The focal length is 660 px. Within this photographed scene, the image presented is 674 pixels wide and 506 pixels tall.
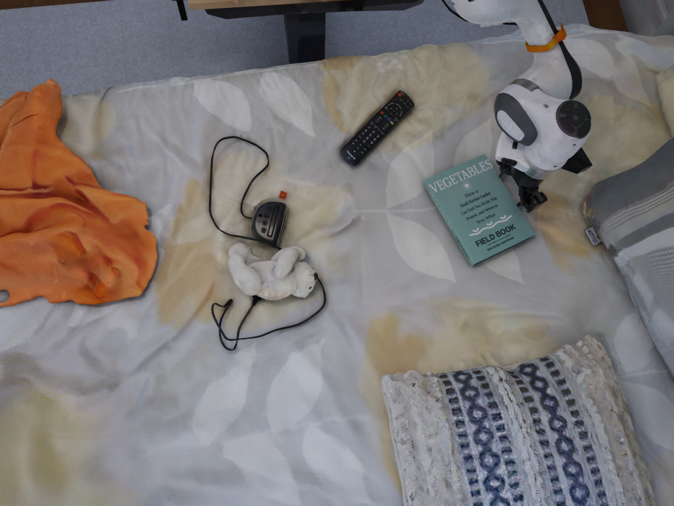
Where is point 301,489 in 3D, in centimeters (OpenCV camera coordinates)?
(-7.0, 46.3, 130.0)

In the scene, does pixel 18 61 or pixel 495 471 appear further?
pixel 18 61

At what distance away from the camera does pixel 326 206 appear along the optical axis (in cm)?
145.8

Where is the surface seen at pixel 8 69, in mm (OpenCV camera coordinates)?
(-1109, -618, 2240)

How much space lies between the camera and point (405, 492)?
48.81 inches

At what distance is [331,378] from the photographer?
1.36 meters

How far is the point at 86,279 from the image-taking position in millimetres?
1343

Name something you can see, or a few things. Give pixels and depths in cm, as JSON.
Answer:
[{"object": "black remote", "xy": [373, 132], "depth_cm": 150.2}, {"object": "teal book", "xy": [484, 195], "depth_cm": 146.9}, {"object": "black electronic gadget", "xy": [263, 228], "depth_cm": 141.6}, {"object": "white plush bear", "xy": [245, 273], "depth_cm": 133.9}]

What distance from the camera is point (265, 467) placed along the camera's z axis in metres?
1.31

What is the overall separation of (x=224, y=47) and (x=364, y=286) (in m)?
1.28

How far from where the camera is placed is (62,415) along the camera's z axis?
130.3 centimetres

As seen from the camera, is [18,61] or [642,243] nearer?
[642,243]

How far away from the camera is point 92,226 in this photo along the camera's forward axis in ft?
4.43

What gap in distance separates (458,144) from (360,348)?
0.52 meters

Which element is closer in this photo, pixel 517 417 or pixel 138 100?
pixel 517 417

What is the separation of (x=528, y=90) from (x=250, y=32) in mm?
1399

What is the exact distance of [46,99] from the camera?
1.42m

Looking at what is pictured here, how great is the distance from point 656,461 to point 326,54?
65.18 inches
